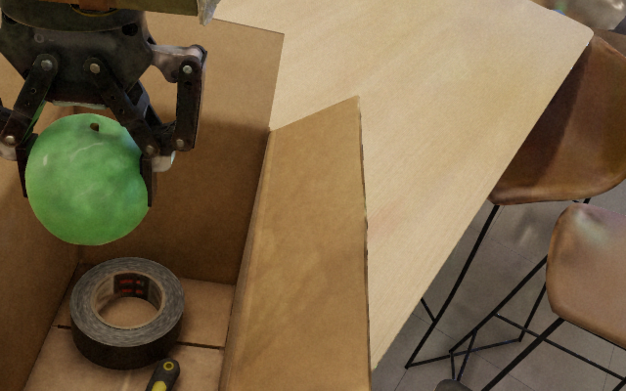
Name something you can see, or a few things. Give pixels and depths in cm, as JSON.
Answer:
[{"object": "round green fruit", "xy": [90, 207], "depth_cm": 34.9}, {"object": "stool", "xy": [585, 293], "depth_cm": 130.6}, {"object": "shifting spanner", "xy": [158, 379], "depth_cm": 66.0}]

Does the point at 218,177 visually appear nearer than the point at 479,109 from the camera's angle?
Yes

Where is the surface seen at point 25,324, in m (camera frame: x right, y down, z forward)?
(-0.288, 0.129, 0.606)

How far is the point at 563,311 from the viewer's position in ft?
4.168

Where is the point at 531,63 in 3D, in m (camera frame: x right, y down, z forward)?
(0.553, -0.335, 1.524)

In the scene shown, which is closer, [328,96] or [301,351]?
[301,351]

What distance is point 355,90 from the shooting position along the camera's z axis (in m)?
1.238

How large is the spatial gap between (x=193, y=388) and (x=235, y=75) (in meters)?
0.352

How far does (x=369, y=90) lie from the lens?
4.101 feet

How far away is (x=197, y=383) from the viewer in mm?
688

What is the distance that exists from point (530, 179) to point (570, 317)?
464 mm

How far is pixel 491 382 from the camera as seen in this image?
1.482 meters

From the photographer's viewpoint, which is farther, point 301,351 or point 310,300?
point 310,300

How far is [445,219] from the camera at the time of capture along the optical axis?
100.5cm

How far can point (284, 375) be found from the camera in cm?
39.5

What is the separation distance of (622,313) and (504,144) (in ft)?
1.492

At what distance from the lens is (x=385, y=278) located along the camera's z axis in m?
0.879

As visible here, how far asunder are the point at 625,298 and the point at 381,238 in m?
0.722
